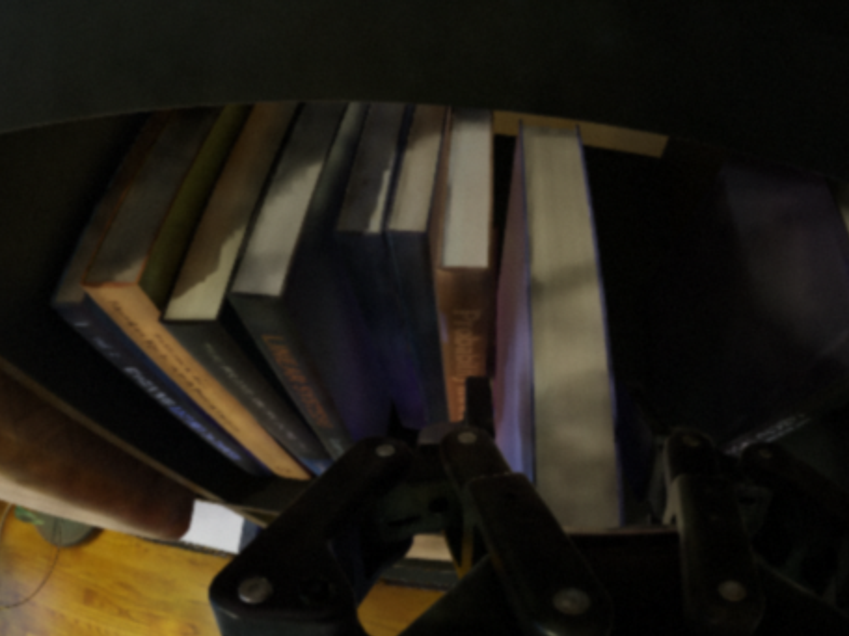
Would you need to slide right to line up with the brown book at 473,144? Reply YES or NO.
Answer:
NO
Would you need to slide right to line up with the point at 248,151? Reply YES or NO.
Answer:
NO
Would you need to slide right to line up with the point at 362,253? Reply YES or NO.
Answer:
NO
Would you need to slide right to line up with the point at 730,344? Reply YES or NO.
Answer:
YES
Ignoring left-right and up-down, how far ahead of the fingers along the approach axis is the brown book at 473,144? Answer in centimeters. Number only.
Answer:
5.7
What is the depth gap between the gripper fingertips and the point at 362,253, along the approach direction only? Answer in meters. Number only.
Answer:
0.046
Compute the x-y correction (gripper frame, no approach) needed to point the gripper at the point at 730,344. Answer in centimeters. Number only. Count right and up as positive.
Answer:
12.2, -2.1
